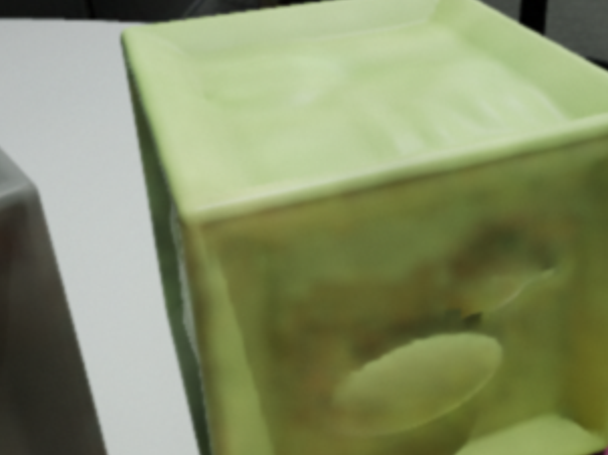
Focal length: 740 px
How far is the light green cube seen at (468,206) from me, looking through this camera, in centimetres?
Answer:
7.8 cm
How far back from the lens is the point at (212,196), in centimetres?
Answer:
6.6 cm
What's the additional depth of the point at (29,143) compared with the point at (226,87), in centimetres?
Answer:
22.2 cm
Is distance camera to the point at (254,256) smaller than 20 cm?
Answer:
yes
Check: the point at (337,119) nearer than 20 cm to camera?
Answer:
yes
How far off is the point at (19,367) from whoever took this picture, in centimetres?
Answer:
8.2 cm
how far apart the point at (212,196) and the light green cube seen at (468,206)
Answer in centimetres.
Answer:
2.8 cm
